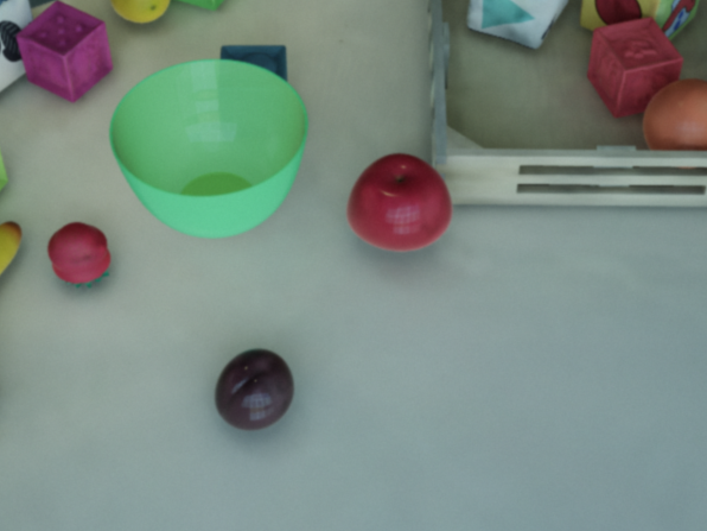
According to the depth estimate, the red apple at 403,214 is 1.033 meters from the camera.
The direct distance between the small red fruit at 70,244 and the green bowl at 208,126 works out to 0.170 meters.
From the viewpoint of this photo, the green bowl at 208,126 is 1.152 meters away.
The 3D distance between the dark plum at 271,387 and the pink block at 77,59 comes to 0.396 meters.
